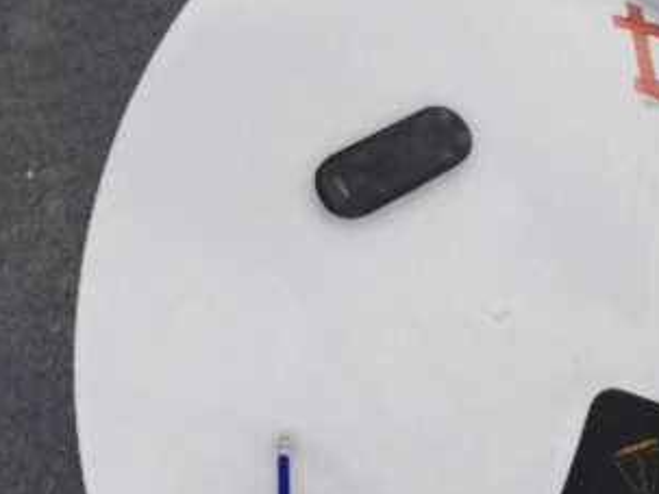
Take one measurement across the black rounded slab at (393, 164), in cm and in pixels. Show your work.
Actual span ~ 4.9 cm
Edge pixels: (376, 131), (408, 191)
Span in pixels = sqrt((408 - 376)**2 + (191 - 131)**2) = 68 px
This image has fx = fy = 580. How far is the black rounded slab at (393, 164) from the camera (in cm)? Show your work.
Distance from the camera = focal length * actual span / span in pixels = 580 * 4.9 / 68 = 41.8 cm
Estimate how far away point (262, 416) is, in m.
0.34
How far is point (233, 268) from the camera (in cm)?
37.8
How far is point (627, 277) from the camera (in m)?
0.38
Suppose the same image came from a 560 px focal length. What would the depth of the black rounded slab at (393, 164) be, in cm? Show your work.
Distance from the camera = focal length * actual span / span in pixels = 560 * 4.9 / 68 = 40.4 cm
